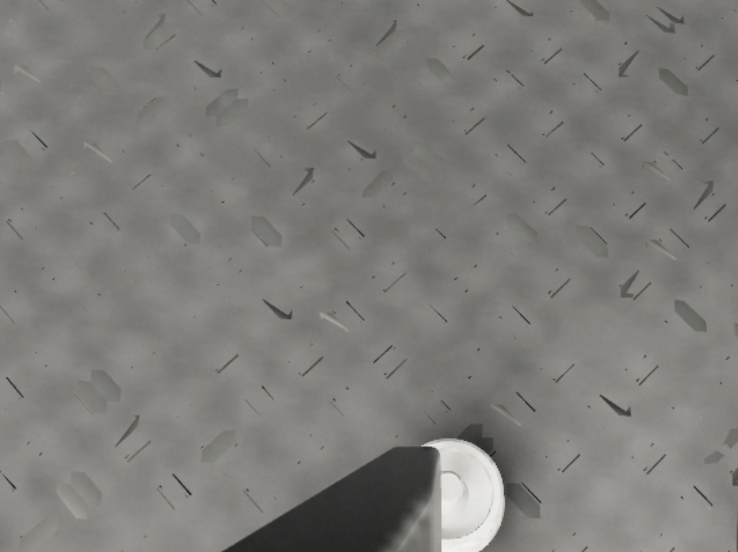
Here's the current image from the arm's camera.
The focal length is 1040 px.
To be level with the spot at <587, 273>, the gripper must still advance six centimetres.
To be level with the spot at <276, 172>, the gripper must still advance seven centimetres.
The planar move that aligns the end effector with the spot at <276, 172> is four centimetres left and two centimetres up.
